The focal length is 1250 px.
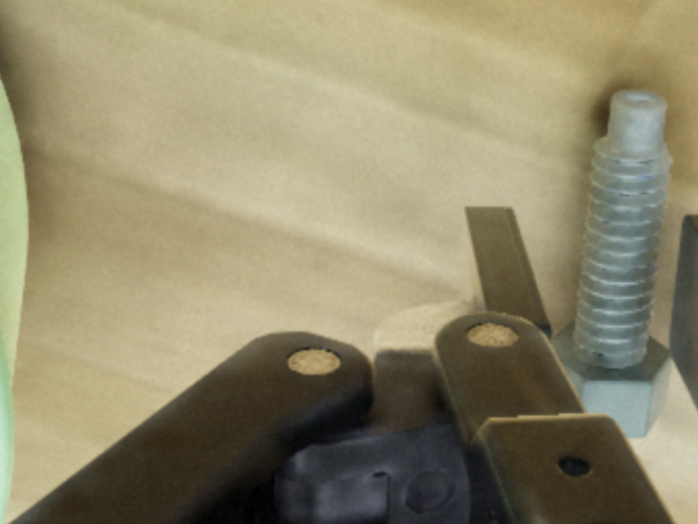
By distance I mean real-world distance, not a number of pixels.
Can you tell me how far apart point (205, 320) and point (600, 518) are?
0.117 metres

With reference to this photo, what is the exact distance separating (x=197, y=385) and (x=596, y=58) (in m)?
0.085

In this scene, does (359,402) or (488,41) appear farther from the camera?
(488,41)

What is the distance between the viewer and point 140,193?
0.189 meters

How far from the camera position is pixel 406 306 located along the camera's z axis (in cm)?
19.9

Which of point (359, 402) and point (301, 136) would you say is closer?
point (359, 402)

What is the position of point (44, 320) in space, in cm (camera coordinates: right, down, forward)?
(-4.9, 0.9, 20.3)

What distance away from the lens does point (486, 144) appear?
182mm

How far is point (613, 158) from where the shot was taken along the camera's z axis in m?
0.172

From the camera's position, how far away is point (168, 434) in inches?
4.33

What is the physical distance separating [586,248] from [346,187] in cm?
3.7

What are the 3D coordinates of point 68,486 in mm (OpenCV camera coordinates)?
(-23, 18, 103)

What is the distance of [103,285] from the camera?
0.199 metres

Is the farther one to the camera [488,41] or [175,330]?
[175,330]

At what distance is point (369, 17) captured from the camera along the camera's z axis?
0.563 ft

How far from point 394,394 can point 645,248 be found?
64 millimetres

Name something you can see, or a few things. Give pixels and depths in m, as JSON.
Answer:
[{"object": "grey screw", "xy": [637, 383], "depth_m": 0.185}]

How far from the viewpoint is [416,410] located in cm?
12.6
